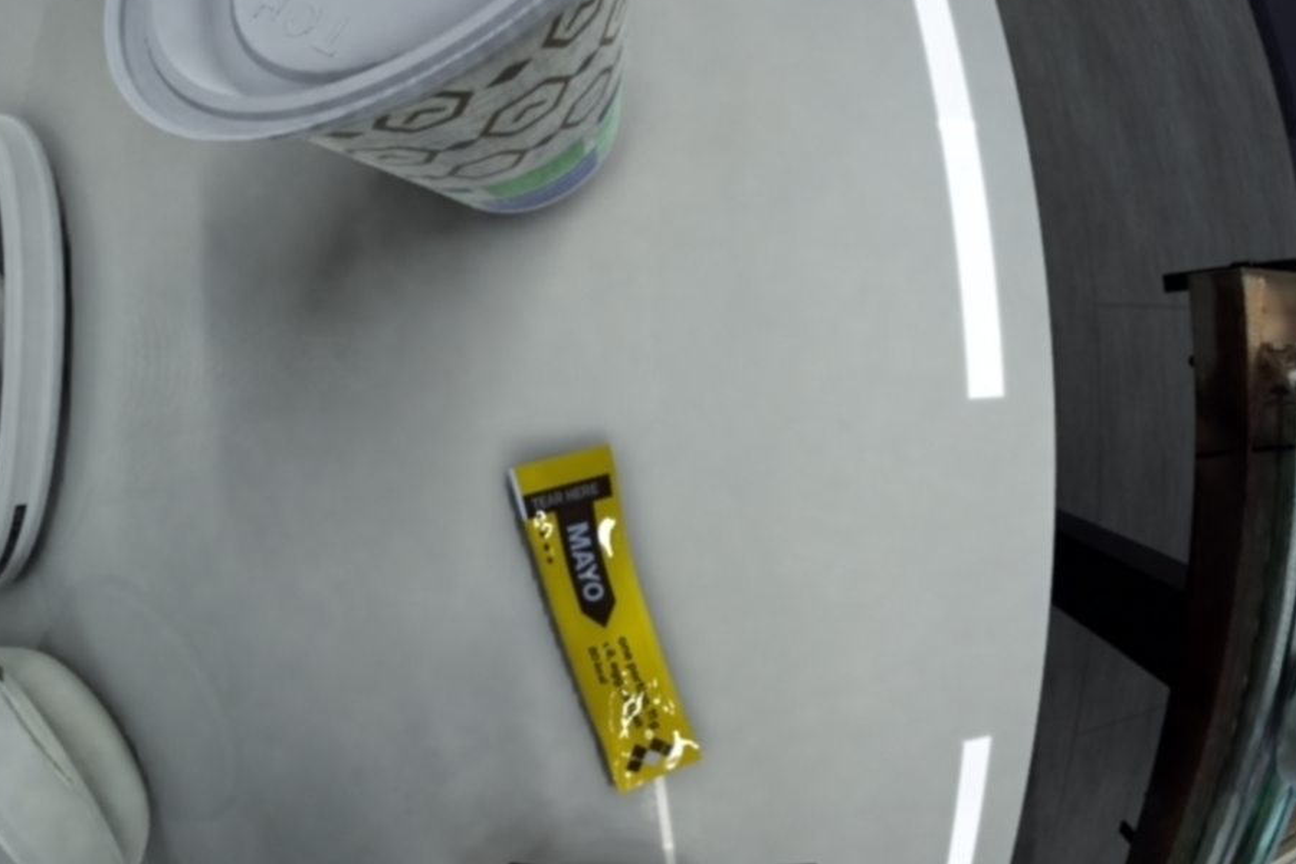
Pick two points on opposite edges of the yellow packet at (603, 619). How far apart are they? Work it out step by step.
Physical size ≈ 2.7 cm
Endpoints: (559, 633), (645, 607)
Apparent size = √((645 - 559)² + (633 - 607)²) = 90 px
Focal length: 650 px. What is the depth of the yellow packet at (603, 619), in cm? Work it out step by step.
Distance = focal length × physical size / apparent size = 650 × 2.7 / 90 = 19.5 cm
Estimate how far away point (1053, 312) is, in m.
1.039
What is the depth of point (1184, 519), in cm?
111.1
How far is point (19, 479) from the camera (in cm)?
15.0
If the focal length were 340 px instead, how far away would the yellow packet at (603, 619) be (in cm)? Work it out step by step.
Distance = focal length × physical size / apparent size = 340 × 2.7 / 90 = 10.2 cm
